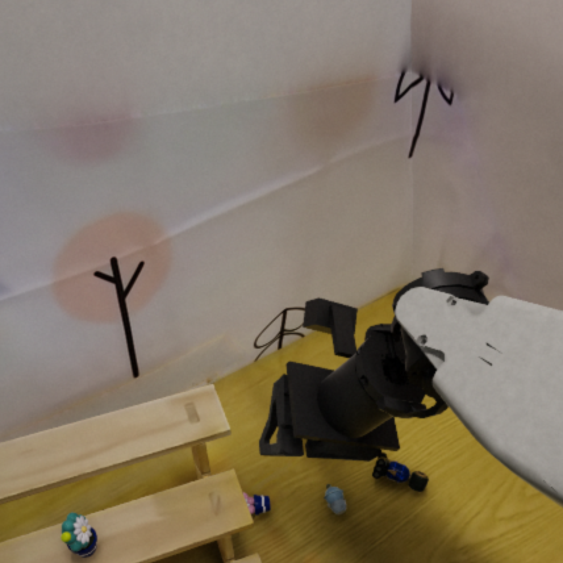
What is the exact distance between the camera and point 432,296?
0.391 meters

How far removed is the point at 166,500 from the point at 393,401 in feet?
0.840

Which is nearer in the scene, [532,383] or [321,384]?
[532,383]

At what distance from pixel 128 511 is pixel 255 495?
15.6 centimetres

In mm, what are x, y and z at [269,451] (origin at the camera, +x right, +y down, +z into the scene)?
(-11, 151, 534)

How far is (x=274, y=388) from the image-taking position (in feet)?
1.711

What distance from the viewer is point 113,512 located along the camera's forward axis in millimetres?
554

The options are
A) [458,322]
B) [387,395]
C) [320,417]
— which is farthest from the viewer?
[320,417]

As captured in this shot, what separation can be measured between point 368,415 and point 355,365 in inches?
1.61

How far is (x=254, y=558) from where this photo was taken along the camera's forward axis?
1.891 ft

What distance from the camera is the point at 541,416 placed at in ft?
1.032

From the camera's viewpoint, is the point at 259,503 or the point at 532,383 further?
the point at 259,503

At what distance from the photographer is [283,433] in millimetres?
494

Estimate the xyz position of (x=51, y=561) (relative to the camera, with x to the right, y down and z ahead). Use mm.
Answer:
(-200, 244, 519)

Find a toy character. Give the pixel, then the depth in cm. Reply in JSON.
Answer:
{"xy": [386, 470], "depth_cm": 67.4}

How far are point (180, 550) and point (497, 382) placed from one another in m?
0.340

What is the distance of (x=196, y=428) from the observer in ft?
1.822

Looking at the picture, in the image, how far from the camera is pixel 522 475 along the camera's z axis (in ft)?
1.017
